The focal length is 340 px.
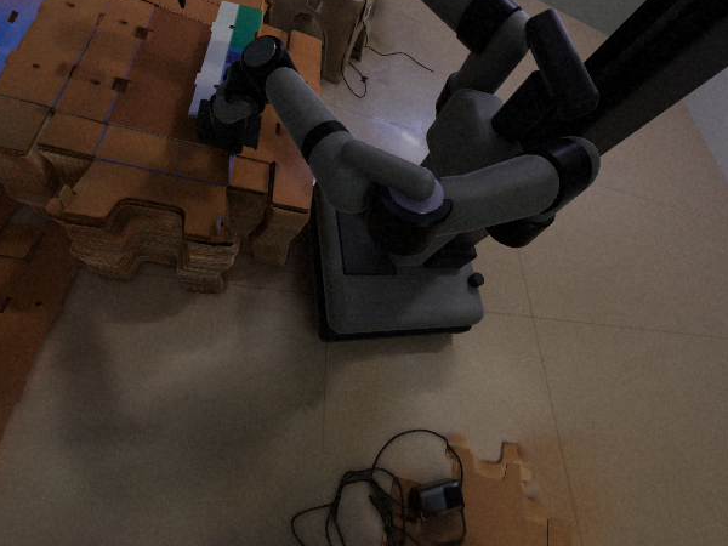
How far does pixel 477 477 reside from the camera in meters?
0.967

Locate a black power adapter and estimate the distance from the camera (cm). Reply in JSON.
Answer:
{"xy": [448, 499], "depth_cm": 87.2}

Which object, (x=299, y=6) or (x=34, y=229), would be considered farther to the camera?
(x=299, y=6)

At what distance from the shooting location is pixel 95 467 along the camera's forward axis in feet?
2.264

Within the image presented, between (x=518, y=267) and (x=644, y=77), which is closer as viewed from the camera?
(x=644, y=77)

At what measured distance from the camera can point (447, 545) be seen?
869 millimetres

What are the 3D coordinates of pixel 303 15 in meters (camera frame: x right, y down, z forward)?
(-0.265, -1.138, 1.485)

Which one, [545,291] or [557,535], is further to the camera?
[545,291]

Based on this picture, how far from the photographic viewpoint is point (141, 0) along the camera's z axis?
0.814m

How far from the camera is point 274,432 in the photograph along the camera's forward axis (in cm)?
83.0

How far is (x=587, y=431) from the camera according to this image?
117.4 centimetres

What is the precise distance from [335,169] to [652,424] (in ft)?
5.357

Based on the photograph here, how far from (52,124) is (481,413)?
1.264 m

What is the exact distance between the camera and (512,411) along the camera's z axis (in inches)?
43.13

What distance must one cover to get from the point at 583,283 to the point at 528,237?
116.8 centimetres

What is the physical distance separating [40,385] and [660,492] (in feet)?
6.163

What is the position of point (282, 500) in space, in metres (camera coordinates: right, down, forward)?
(-0.192, 0.533, 0.783)

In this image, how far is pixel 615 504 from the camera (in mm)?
1102
